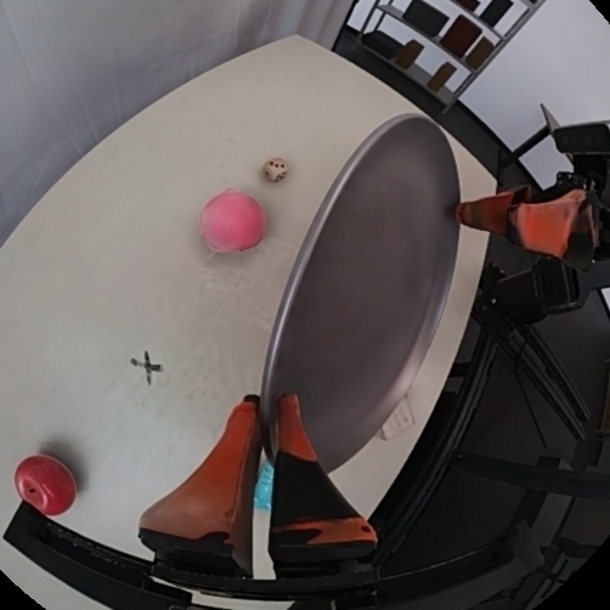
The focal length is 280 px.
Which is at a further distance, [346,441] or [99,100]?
[99,100]

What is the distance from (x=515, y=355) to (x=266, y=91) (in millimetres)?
746

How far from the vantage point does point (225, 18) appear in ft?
1.206

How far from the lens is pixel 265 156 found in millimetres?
398

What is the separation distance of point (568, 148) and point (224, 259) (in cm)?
39.9

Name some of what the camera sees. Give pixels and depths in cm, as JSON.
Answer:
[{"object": "red toy apple", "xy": [56, 496], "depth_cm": 17.4}, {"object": "metallic plate", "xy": [399, 252], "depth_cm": 17.8}, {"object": "pink toy peach", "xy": [237, 220], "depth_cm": 28.3}]

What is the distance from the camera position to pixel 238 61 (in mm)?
433

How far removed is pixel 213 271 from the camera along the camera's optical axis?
34.2 centimetres

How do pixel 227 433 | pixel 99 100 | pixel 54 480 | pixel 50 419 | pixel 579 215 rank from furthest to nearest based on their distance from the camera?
pixel 99 100, pixel 50 419, pixel 54 480, pixel 579 215, pixel 227 433

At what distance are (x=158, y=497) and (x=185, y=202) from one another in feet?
1.299

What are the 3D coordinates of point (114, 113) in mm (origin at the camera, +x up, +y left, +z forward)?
(357, 360, 359)

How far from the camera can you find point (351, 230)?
0.414 feet

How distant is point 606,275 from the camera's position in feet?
0.860

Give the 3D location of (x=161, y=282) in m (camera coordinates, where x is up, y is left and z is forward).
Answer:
(0.025, 0.179, 0.319)

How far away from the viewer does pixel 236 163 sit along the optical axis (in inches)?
14.99

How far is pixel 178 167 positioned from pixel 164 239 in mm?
122

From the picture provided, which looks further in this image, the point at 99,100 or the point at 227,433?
the point at 99,100

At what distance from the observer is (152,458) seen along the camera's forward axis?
0.274 m
